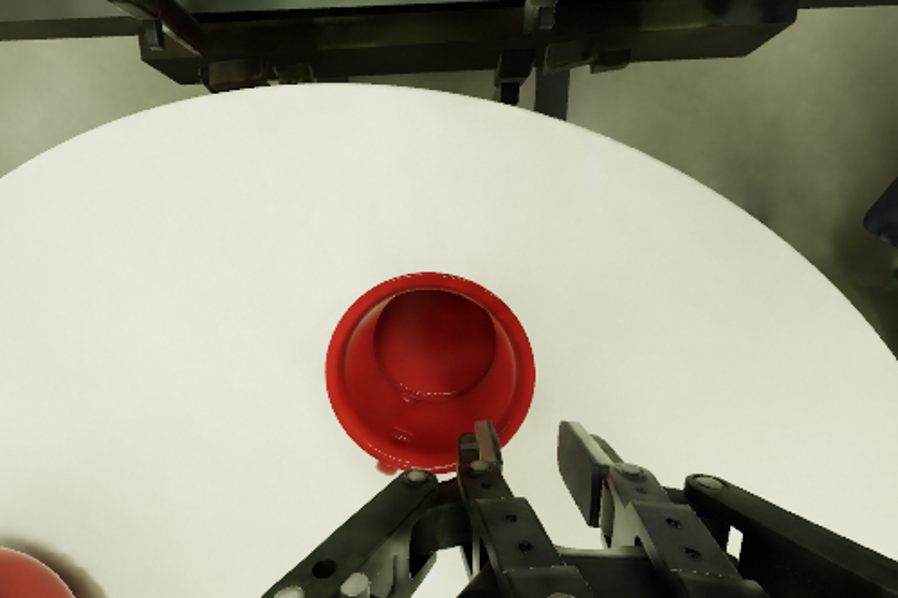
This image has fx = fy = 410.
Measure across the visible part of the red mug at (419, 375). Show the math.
Actual size ≈ 9.2 cm
Edges: (336, 417), (522, 324)
Apparent size = √((522 − 336)² + (417 − 324)²) = 208 px
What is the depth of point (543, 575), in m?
0.069
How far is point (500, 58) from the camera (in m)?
0.264
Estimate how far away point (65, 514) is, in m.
0.310
